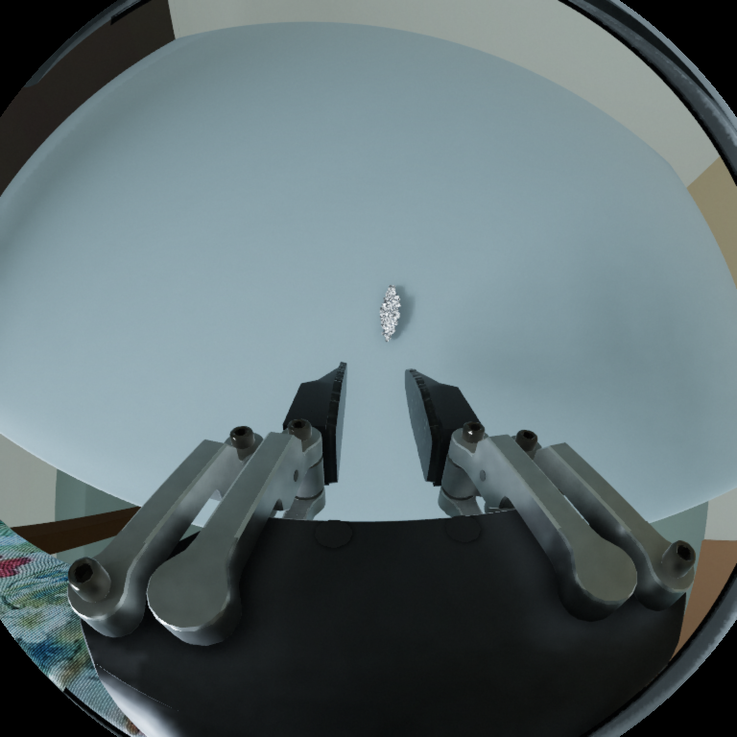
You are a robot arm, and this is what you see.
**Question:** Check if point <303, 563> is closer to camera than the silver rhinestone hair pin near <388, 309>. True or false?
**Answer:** true

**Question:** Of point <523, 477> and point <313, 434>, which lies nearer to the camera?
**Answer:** point <523, 477>

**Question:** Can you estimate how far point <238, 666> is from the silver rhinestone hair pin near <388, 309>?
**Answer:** 0.205 m

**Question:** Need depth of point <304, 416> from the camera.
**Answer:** 0.079 m

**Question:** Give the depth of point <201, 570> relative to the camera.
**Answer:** 0.027 m

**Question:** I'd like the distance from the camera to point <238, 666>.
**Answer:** 0.021 m

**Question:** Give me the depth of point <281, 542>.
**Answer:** 0.040 m

